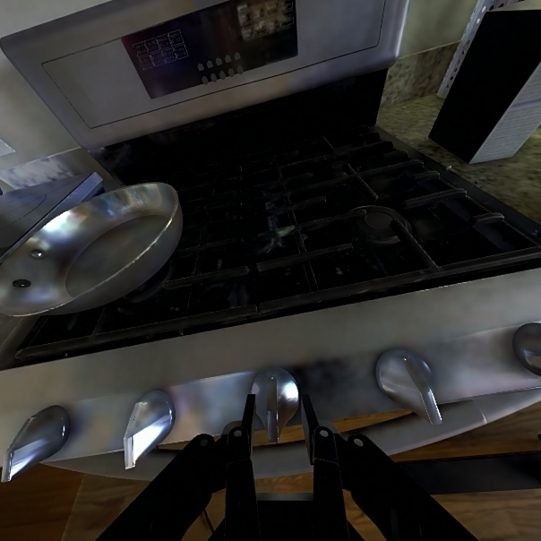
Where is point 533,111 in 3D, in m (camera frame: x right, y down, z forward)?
(0.399, -0.241, 0.232)

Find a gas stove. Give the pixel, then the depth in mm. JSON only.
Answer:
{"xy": [520, 240], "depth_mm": 197}

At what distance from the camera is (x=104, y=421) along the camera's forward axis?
0.631 ft

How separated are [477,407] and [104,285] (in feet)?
1.450

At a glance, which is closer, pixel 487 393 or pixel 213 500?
pixel 487 393

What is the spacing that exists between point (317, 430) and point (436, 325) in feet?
0.509

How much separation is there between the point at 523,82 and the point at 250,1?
44.1cm

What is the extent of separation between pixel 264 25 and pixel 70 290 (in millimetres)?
571

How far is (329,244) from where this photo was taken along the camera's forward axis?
0.285 m

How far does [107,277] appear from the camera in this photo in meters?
0.272

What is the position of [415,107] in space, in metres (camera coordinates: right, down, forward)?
(0.432, -0.482, 0.464)

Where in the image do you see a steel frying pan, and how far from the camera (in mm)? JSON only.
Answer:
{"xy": [63, 267], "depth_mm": 303}

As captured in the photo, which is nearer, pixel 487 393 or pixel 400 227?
pixel 487 393

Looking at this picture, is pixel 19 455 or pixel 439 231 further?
pixel 439 231

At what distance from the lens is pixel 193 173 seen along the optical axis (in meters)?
0.464

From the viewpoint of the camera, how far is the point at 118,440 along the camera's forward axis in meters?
0.187

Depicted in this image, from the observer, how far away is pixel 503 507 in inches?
24.32

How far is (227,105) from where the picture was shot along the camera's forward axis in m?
0.369

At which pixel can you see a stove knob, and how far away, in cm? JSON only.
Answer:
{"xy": [279, 393], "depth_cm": 15.4}

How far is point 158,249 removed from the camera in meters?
0.228
